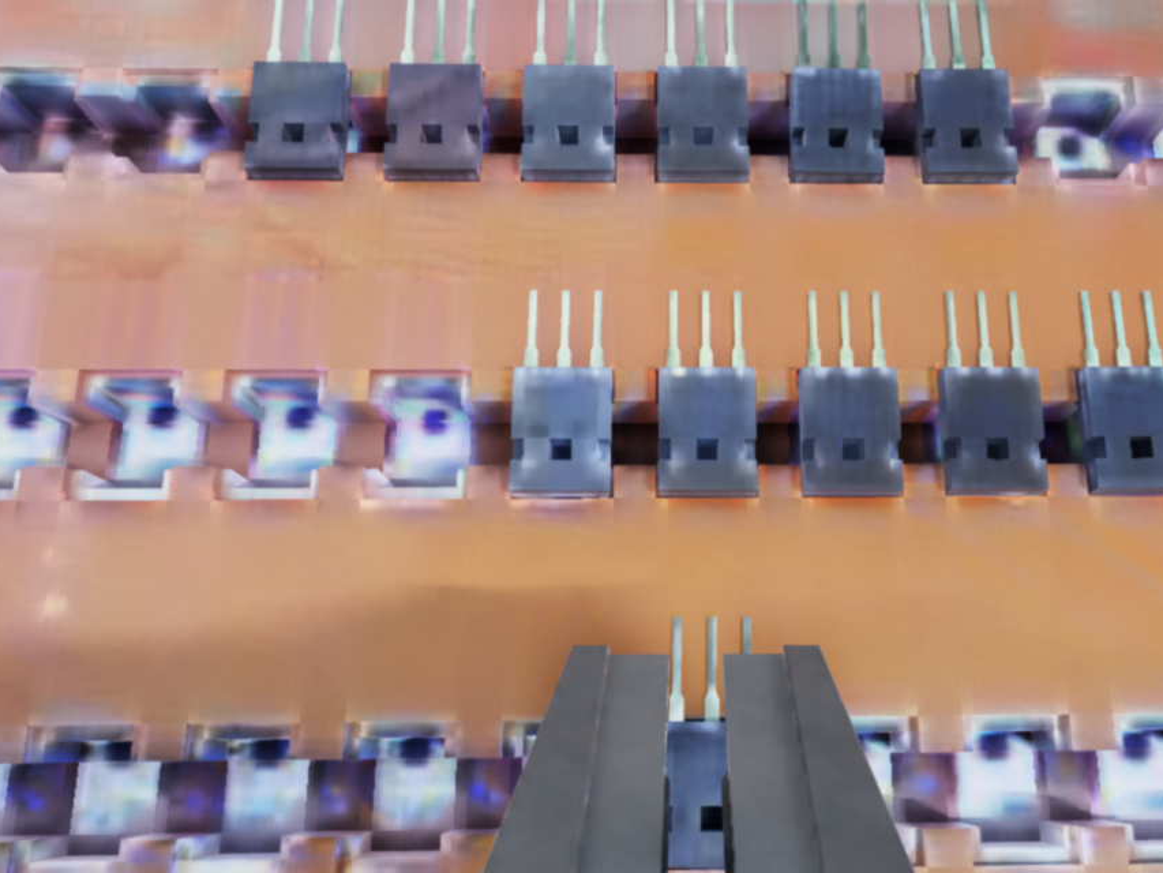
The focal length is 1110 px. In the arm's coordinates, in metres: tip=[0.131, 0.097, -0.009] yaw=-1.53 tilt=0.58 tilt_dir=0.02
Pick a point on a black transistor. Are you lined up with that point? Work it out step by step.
Black transistor: at (971, 115)
Going straight down, the gripper lands at: (692, 741)
Error right in the image ~ 0.049 m
Error up in the image ~ 0.107 m
Image right, in the arm's axes = (cos(yaw), sin(yaw)) = (cos(-1.53), sin(-1.53)) = (0.041, -0.999)
Image up, in the arm's axes = (-sin(yaw), cos(yaw)) = (0.999, 0.041)
Move = error right * image right + error up * image up = 0.049 * (0.041, -0.999) + 0.107 * (0.999, 0.041) = (0.109, -0.045) m
Goal = tip + move = (0.131, 0.097) + (0.109, -0.045) = (0.240, 0.052) m
Length of the move = sqrt(0.109**2 + (-0.045)**2) = 0.118 m
Lined up (within 0.02 m)? 0.118 >= 0.02, so no
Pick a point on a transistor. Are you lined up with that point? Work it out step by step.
Transistor: at (836, 416)
Going straight down, the gripper lands at: (692, 741)
Error right in the image ~ 0.023 m
Error up in the image ~ 0.051 m
Image right, in the arm's axes = (cos(yaw), sin(yaw)) = (cos(-1.53), sin(-1.53)) = (0.041, -0.999)
Image up, in the arm's axes = (-sin(yaw), cos(yaw)) = (0.999, 0.041)
Move = error right * image right + error up * image up = 0.023 * (0.041, -0.999) + 0.051 * (0.999, 0.041) = (0.052, -0.021) m
Goal = tip + move = (0.131, 0.097) + (0.052, -0.021) = (0.183, 0.076) m
Length of the move = sqrt(0.052**2 + (-0.021)**2) = 0.056 m
Lined up (within 0.02 m)? 0.056 >= 0.02, so no
